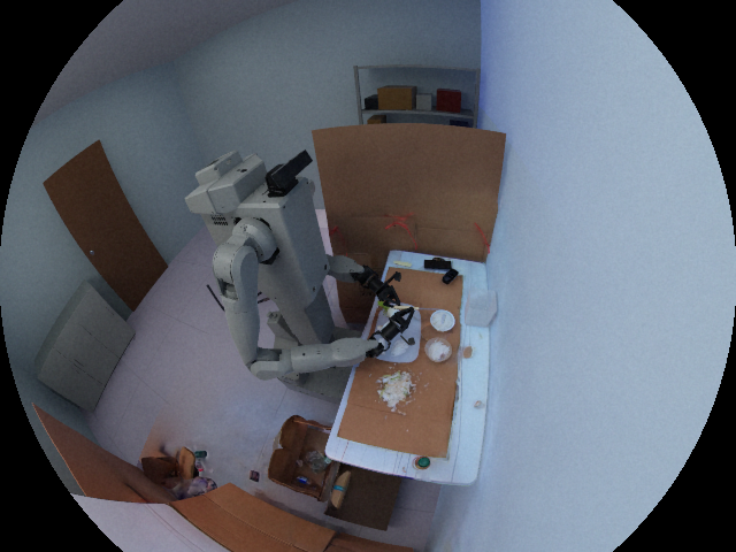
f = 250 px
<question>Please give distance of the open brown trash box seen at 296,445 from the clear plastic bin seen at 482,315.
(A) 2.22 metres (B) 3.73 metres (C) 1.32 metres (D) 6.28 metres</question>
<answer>(C)</answer>
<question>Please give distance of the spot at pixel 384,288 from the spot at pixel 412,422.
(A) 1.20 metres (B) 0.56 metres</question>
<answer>(B)</answer>
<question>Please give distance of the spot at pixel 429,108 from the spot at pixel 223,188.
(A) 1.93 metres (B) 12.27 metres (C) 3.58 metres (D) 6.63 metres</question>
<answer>(A)</answer>
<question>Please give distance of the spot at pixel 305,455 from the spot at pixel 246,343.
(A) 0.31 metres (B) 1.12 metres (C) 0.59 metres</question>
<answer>(B)</answer>
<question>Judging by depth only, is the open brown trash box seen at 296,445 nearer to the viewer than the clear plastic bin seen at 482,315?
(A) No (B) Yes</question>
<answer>(A)</answer>
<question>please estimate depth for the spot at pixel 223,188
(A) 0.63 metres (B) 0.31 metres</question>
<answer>(A)</answer>
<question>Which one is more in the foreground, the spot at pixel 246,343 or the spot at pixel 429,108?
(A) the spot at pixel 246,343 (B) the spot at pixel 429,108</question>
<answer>(A)</answer>
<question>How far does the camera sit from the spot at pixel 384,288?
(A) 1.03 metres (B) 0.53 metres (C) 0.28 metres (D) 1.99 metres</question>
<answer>(A)</answer>
